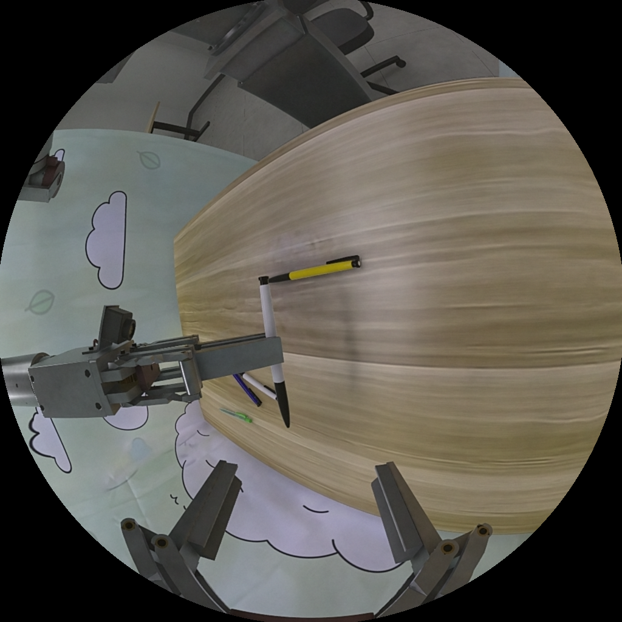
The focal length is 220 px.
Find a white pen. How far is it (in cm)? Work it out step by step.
Position in the image: (266, 305)
Edge pixels: (262, 275), (271, 336)
Size in the image = √((271 − 262)² + (336 − 275)²) = 62 px
Physical size ≈ 4.9 cm
Distance from the camera = focal length × physical size / size in the image = 220 × 4.9 / 62 = 17.4 cm
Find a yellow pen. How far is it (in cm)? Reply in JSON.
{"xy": [342, 266], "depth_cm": 21.5}
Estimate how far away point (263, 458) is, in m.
0.412
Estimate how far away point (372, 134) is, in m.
0.171
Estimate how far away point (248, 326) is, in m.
0.343
